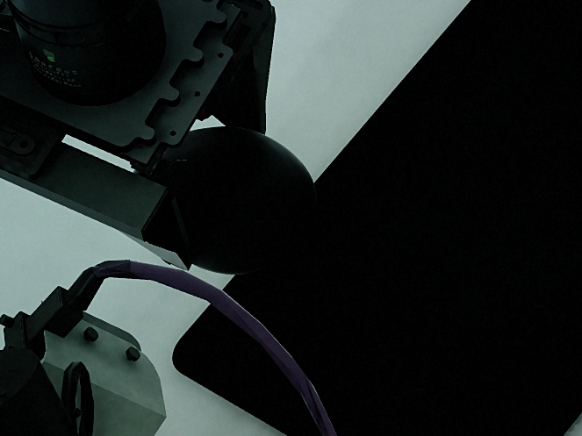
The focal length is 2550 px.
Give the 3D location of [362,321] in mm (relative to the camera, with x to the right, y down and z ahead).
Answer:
(31, 45, 1105)

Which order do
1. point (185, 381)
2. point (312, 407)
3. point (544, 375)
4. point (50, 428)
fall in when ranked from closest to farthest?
point (50, 428) → point (312, 407) → point (544, 375) → point (185, 381)

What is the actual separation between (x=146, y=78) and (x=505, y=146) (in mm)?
188

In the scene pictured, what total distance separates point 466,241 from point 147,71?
172mm

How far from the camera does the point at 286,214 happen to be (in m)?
1.075

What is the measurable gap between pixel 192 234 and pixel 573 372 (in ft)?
0.568

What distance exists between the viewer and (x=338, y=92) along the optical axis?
1.209 meters

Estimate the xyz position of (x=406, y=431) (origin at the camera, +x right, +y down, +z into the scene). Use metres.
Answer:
(0.048, 0.088, 1.054)

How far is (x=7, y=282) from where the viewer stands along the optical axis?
1233 millimetres

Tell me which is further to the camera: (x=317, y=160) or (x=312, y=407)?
(x=317, y=160)

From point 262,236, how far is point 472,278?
0.304 ft

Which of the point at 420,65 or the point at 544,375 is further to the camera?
the point at 420,65

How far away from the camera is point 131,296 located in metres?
1.187

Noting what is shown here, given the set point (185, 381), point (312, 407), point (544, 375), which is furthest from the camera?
point (185, 381)

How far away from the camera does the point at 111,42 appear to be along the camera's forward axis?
98.8 centimetres

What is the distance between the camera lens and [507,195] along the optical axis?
1112 millimetres

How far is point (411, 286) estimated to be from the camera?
1.104 metres

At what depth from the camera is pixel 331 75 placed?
1.218 meters

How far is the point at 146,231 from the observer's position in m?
1.029

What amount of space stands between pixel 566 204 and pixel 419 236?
0.228ft

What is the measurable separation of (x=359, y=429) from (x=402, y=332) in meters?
0.049

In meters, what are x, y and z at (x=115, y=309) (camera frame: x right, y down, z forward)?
(-0.082, 0.042, 1.186)

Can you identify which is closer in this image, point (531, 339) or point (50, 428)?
point (50, 428)
